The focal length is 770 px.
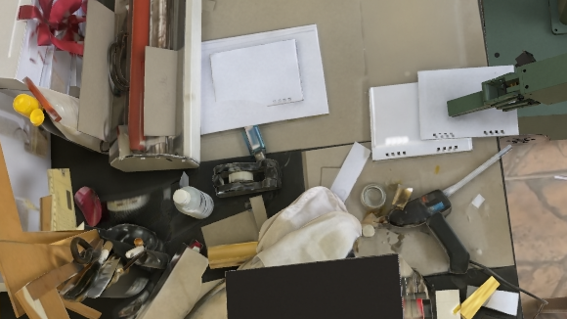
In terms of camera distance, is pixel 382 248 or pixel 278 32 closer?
pixel 382 248

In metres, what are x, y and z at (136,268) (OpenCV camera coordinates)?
(-0.221, 0.164, 1.180)

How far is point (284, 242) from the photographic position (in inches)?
42.76

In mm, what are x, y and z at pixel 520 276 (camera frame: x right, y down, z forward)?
(586, 289, 1880)

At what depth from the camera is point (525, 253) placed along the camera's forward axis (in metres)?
1.888

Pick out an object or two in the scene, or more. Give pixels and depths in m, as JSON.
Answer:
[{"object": "black tape dispenser", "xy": [266, 177], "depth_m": 1.201}]

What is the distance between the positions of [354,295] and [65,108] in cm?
59.5

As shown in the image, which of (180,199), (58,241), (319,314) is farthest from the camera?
(180,199)

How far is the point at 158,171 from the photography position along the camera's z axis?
4.169 feet

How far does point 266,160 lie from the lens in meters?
1.201

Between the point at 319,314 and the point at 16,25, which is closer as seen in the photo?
the point at 319,314

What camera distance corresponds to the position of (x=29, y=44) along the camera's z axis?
1.161 m

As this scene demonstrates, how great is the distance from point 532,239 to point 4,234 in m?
1.324

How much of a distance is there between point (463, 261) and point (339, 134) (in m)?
0.276

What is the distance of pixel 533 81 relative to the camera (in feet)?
3.367

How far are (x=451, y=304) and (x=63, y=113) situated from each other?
2.035 ft

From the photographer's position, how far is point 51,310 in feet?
2.925

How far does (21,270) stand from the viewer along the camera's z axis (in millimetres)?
922
